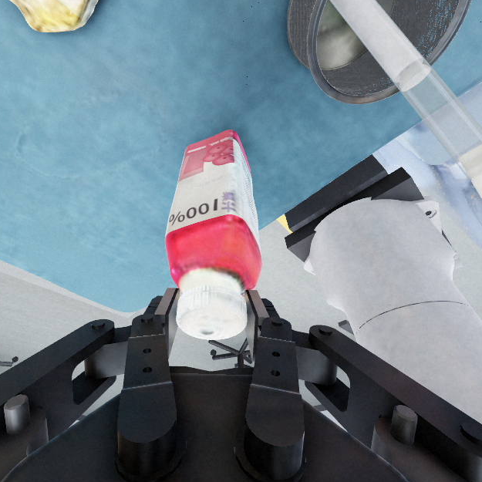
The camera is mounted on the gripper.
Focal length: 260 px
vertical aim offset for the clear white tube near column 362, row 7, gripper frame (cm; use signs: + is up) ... +18.7
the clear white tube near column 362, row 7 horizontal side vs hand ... right
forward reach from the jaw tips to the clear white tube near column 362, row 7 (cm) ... 5.8
